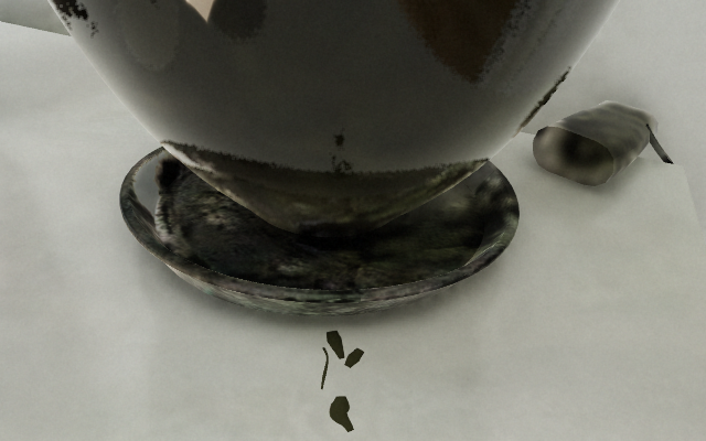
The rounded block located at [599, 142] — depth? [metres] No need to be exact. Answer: 0.26
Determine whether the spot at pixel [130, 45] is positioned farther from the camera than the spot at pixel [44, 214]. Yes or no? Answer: No.
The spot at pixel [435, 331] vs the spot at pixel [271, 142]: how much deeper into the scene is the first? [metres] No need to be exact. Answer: 0.04
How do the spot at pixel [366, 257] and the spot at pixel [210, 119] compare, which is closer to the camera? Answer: spot at pixel [210, 119]
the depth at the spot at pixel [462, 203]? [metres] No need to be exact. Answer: 0.24
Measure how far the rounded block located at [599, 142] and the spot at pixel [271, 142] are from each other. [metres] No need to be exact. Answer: 0.21
